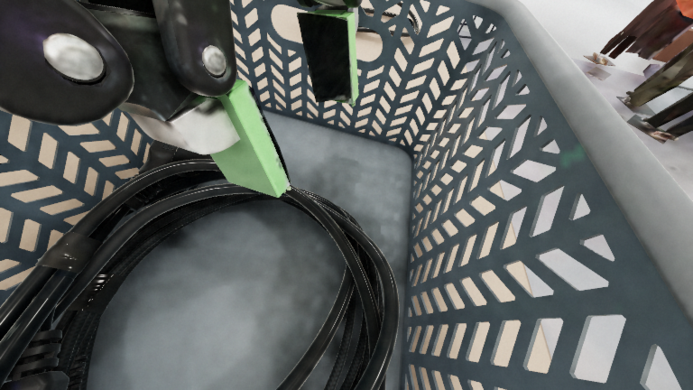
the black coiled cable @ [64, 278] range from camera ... 92 millimetres
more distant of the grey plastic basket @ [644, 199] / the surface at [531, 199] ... The surface at [531, 199]
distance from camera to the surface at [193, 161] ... 125 millimetres
